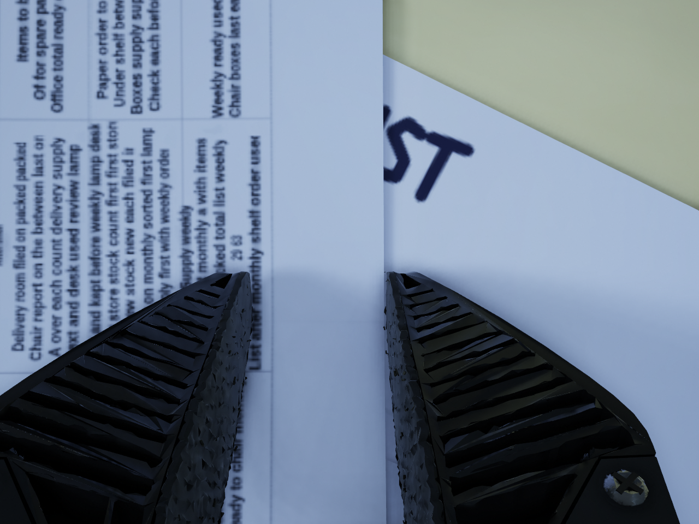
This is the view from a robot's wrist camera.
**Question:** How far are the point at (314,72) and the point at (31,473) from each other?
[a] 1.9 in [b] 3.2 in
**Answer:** b

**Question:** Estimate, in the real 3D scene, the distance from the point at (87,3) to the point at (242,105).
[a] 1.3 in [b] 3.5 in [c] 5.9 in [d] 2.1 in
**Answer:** a

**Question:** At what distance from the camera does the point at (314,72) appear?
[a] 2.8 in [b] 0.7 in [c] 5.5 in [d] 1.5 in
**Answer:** c

